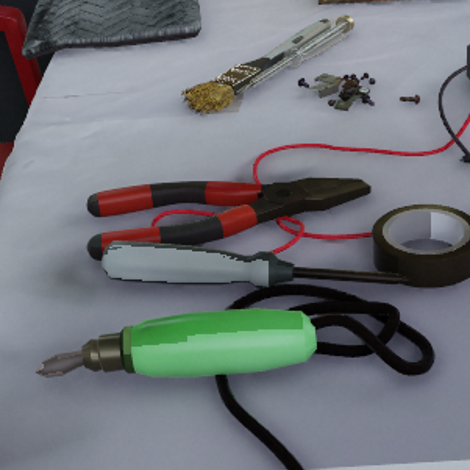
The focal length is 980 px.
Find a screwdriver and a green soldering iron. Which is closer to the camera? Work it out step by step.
Screwdriver: at (152, 255), depth ~ 58.0 cm
Green soldering iron: at (235, 341), depth ~ 49.3 cm
Comparison: 49.3 < 58.0
Answer: green soldering iron
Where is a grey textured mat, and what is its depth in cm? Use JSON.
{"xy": [131, 2], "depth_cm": 100.1}
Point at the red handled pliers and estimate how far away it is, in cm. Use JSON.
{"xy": [274, 195], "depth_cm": 63.9}
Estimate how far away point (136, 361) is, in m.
0.502
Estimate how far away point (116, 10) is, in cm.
99.2
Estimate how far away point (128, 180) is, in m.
0.712
